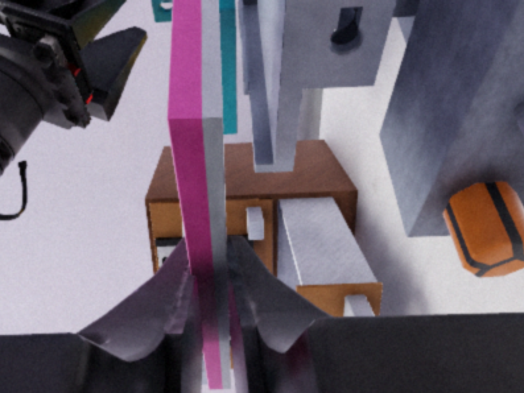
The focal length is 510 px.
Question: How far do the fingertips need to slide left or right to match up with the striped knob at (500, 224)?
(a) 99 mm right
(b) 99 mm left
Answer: a

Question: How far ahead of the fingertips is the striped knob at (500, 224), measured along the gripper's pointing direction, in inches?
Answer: 0.6 in

